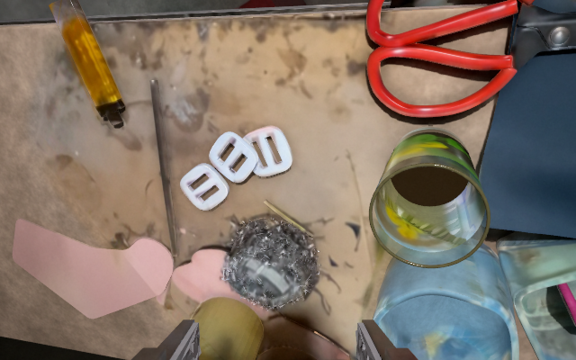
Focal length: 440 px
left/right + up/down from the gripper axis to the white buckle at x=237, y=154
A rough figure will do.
4cm left / 8cm up
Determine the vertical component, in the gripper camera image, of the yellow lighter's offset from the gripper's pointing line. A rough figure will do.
16cm up
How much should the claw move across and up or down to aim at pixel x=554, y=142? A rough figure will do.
18cm right / 9cm up
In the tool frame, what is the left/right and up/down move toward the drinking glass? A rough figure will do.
11cm right / 4cm up
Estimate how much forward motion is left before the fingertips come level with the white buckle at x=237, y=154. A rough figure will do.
about 19cm
